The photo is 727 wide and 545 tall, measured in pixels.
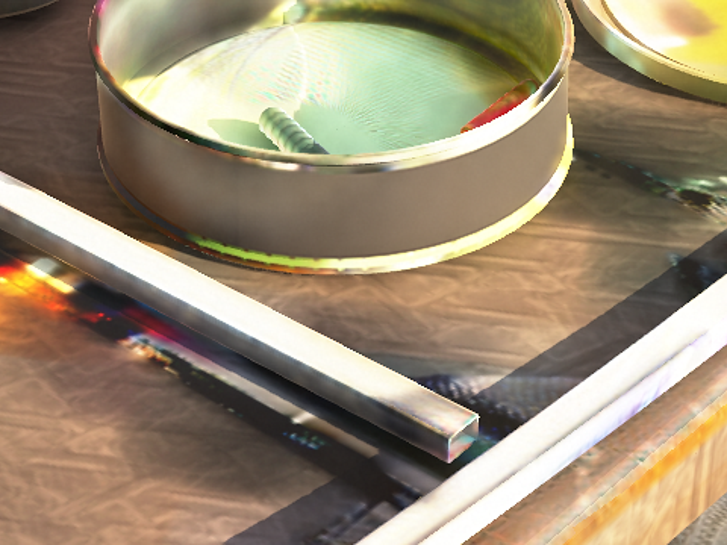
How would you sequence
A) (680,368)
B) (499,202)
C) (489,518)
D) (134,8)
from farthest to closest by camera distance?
1. (134,8)
2. (499,202)
3. (680,368)
4. (489,518)

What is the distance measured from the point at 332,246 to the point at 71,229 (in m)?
0.069

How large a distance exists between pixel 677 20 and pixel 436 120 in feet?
0.294

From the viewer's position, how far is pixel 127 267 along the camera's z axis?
778 mm

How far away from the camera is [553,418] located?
72.2 cm

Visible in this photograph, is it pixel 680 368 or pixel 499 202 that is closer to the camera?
pixel 680 368

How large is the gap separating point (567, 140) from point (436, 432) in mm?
138

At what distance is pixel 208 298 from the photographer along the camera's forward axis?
767 mm

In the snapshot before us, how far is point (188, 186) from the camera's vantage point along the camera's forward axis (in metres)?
0.788

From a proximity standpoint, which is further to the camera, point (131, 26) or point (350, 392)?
point (131, 26)

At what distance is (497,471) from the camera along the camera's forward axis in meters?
0.703

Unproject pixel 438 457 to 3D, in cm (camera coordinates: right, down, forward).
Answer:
(1.8, 4.5, 73.0)

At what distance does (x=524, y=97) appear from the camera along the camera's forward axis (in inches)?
33.28

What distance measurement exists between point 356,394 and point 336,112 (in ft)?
0.431

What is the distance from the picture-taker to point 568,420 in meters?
0.722

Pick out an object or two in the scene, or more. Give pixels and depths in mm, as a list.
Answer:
- long off-white strip [614,397]: 730 mm

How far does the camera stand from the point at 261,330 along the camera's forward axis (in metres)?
0.757

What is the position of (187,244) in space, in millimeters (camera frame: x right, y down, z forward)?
(-47, -7, 798)
